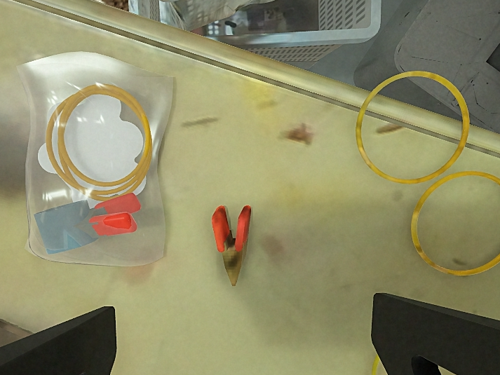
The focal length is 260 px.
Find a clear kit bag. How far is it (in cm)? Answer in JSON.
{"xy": [114, 204], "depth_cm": 10.0}
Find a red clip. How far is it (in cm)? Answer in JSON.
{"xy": [233, 263], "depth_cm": 11.3}
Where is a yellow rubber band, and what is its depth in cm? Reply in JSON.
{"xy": [416, 214], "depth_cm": 11.3}
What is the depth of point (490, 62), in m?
0.584
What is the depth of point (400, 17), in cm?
67.7
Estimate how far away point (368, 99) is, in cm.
10.8
